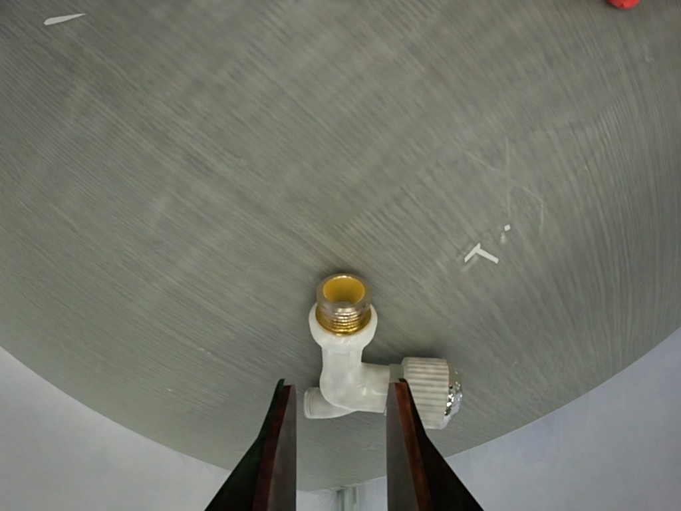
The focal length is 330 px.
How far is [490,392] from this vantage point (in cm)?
20.8

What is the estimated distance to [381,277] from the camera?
13.8 centimetres

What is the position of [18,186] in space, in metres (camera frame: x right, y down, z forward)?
(-0.156, -0.033, 0.103)

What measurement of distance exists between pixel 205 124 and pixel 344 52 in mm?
50

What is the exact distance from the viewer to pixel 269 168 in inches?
4.24

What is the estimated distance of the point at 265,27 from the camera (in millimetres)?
79

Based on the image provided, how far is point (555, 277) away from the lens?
0.461 feet

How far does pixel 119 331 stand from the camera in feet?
0.54

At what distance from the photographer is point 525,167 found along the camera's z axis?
0.350 feet

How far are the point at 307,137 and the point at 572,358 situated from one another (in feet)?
0.75

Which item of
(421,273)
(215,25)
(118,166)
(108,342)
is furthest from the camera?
(108,342)

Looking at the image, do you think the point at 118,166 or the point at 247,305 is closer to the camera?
the point at 118,166

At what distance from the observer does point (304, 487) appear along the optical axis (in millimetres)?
370

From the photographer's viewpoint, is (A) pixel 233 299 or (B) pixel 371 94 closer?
(B) pixel 371 94

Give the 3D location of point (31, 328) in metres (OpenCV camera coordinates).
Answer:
(-0.237, 0.056, 0.170)

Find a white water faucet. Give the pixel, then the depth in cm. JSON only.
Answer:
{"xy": [342, 341], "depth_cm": 12.1}

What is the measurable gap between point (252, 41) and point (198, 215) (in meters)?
0.07

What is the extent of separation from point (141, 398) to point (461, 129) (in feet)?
0.93
